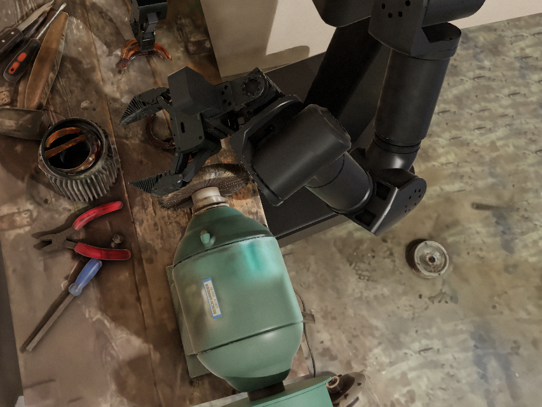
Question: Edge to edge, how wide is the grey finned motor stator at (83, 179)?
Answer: Around 0.136m

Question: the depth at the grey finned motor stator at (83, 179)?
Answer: Around 0.993m

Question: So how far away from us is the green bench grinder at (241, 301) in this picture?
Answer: Around 0.806m

